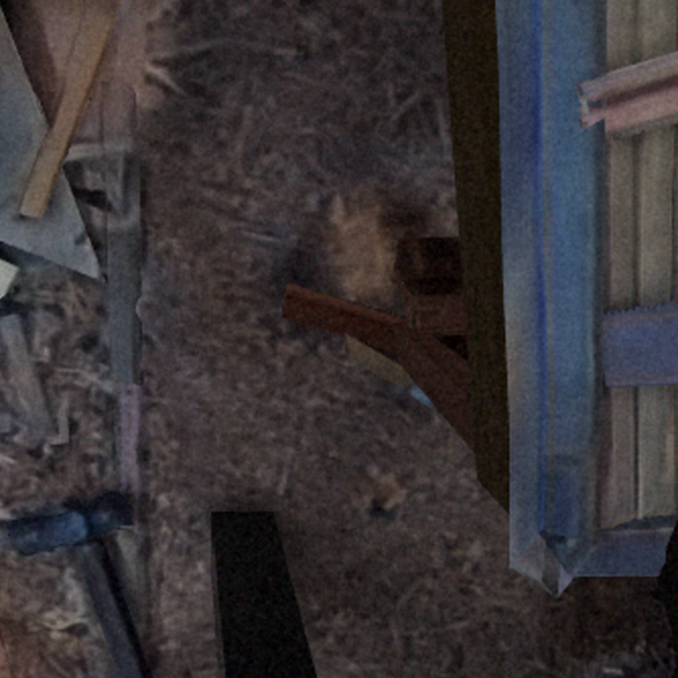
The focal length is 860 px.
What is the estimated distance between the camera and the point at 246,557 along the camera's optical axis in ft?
2.290

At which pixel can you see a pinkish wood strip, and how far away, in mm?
[634, 104], 388 mm

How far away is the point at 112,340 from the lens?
732mm

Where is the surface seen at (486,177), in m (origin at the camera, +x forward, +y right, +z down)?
(0.421, 0.066, -0.077)

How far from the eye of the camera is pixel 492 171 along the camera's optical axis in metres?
0.421

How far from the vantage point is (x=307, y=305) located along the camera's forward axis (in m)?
0.732

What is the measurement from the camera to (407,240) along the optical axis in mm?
732

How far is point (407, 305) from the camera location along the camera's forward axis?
73.9 cm

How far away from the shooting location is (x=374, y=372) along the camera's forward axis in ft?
2.453

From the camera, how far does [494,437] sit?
1.516ft
